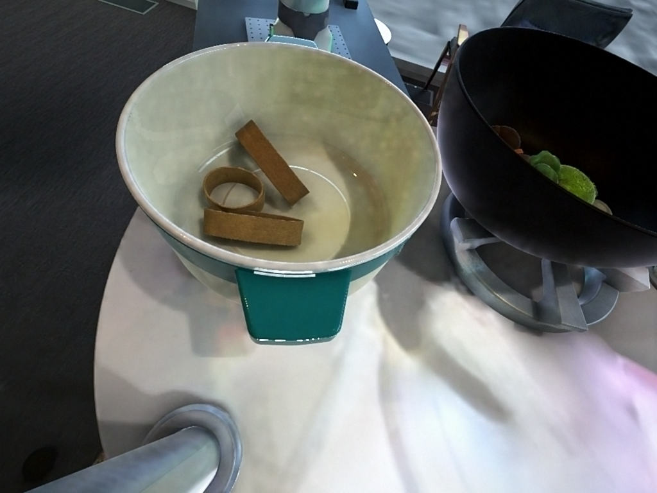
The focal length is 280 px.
Distance of pixel (435, 477) relative to the brown band at (258, 151)? [inches] Number only.
7.3
For pixel (644, 109) and pixel (435, 477), how much farther from the camera is the first? [inches] Number only.
2.3
How far does the camera sit from the brown band at (258, 151)? [inches] Number only.
5.9
Pixel (247, 296) closer than pixel (652, 435)? Answer yes or no.
Yes.
What's the distance from my viewpoint to pixel (428, 137)? [inches] Number only.
5.0
Compute the depth of pixel (583, 492) in camera coordinates. [inches] Number only.
5.7
How much distance separates the camera from pixel (206, 30)? [inches] Number only.
32.7
